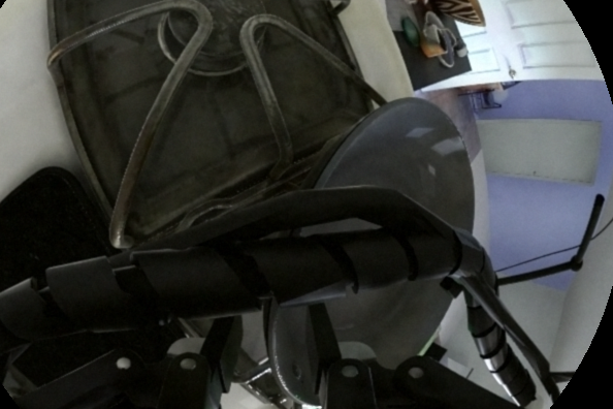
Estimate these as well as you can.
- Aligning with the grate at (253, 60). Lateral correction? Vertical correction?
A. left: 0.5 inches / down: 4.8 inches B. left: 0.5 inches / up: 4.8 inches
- B. left: 0.5 inches / up: 4.8 inches
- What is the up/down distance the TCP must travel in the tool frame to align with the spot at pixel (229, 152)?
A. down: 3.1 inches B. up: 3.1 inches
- B. up: 3.1 inches
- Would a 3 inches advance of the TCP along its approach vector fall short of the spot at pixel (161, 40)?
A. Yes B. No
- B. No
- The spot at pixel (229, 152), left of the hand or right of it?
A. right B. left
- B. left
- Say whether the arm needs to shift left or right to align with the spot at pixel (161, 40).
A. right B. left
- B. left
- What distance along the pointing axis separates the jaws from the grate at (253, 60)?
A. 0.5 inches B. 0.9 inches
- B. 0.9 inches
